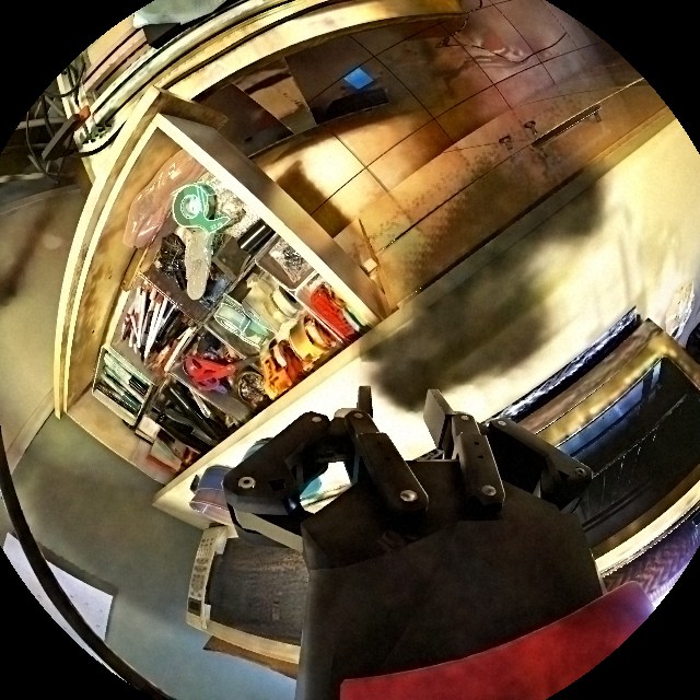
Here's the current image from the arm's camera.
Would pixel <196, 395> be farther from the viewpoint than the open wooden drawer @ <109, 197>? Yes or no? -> yes
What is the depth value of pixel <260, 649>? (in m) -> about 0.231 m
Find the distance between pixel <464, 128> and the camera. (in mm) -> about 792 mm
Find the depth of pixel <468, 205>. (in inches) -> about 13.0 in
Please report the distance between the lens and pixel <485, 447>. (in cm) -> about 9.0 cm
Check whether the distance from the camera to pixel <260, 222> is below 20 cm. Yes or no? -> no
